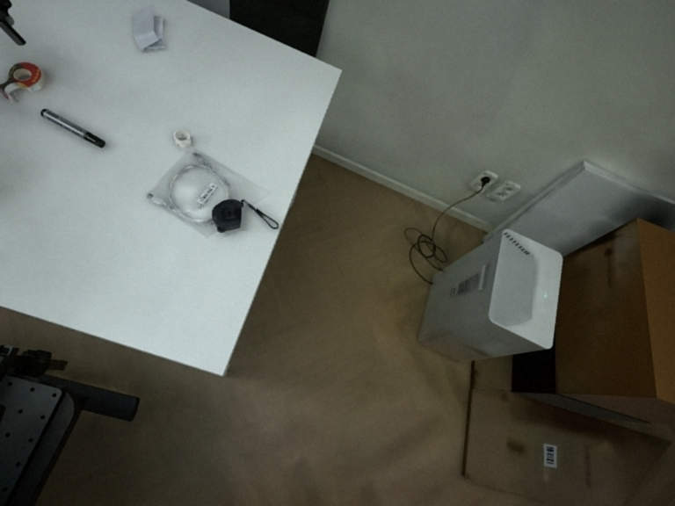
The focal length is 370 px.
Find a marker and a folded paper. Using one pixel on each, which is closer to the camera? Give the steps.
Marker: pixel (47, 113), depth ≈ 69.5 cm
Folded paper: pixel (144, 35), depth ≈ 81.6 cm
Compare the depths: 69.5 < 81.6
Closer to the camera: marker
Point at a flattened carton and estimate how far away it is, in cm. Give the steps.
Pixel: (520, 444)
Edges: (548, 501), (572, 411)
Span in pixels = √((572 - 548)² + (501 - 411)²) = 93 px
Real span ≈ 37.5 cm
Depth = focal length × real span / span in pixels = 370 × 37.5 / 93 = 149.2 cm
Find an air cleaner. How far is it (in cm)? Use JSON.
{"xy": [459, 315], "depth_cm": 123.5}
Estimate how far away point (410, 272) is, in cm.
163.8
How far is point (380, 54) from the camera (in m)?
1.204
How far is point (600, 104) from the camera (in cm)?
111.6
